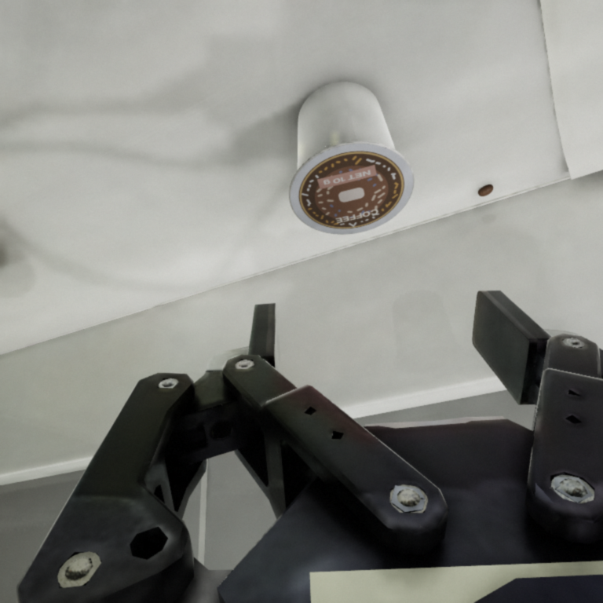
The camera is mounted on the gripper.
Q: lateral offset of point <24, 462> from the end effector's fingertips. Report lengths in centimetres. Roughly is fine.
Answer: left by 21
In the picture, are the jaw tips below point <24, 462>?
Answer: no
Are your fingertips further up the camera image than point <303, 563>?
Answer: yes
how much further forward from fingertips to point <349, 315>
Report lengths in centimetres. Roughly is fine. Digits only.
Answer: 8
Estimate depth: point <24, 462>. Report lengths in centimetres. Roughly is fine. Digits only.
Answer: 31
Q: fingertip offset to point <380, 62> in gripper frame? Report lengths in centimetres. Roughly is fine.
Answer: right by 1, up by 9, forward by 6
